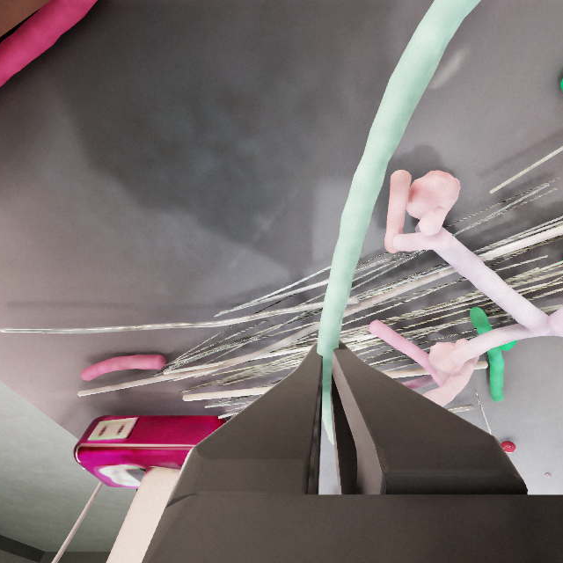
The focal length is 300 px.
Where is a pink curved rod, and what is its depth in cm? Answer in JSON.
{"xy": [148, 361], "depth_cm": 18.3}
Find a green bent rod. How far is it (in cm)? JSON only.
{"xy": [495, 363], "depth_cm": 16.7}
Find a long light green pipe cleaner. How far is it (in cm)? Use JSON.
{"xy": [428, 47], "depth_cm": 5.7}
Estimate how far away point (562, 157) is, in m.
0.11
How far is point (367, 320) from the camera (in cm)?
16.4
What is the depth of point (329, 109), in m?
0.10
